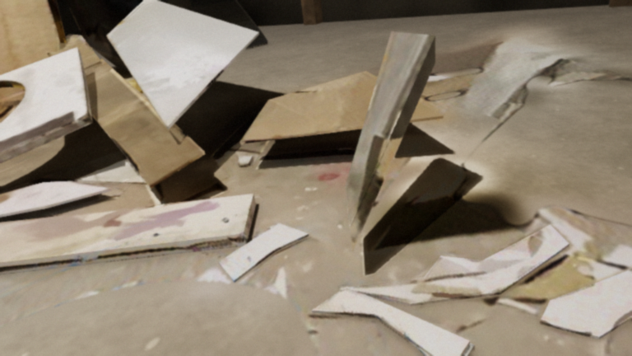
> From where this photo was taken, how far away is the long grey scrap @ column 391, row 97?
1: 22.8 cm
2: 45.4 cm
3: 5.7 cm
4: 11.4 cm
2
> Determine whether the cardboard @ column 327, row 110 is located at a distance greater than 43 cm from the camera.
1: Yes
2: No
1
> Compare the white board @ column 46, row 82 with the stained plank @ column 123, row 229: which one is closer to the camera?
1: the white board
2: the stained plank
2
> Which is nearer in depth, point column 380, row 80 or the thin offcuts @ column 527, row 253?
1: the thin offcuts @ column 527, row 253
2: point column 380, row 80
1
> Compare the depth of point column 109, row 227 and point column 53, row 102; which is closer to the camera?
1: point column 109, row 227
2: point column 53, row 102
1
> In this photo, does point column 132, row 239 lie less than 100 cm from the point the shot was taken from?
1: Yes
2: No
1
